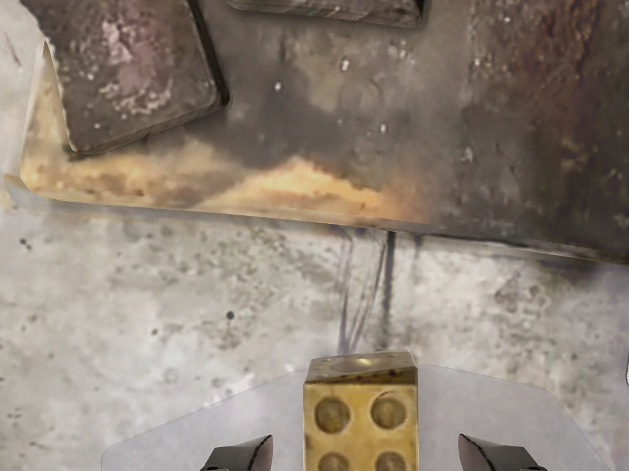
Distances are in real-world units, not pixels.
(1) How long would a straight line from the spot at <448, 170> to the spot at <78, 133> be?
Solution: ~4.8 inches
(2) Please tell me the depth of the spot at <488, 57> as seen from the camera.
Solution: ~9.2 inches
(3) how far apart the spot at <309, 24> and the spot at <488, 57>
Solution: ~2.4 inches
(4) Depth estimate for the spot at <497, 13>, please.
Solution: ~9.2 inches
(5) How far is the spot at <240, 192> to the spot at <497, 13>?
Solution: ~4.2 inches
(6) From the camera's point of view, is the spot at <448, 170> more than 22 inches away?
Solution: nope
